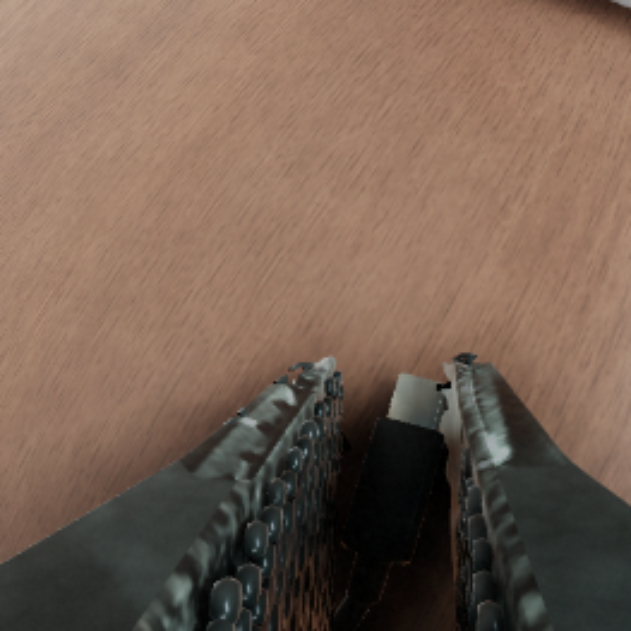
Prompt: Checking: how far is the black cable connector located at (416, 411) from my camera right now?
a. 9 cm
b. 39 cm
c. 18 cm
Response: a.

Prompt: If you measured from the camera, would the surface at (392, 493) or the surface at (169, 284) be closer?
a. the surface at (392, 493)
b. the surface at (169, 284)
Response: a.

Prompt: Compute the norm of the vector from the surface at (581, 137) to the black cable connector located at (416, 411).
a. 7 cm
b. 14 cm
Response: a.

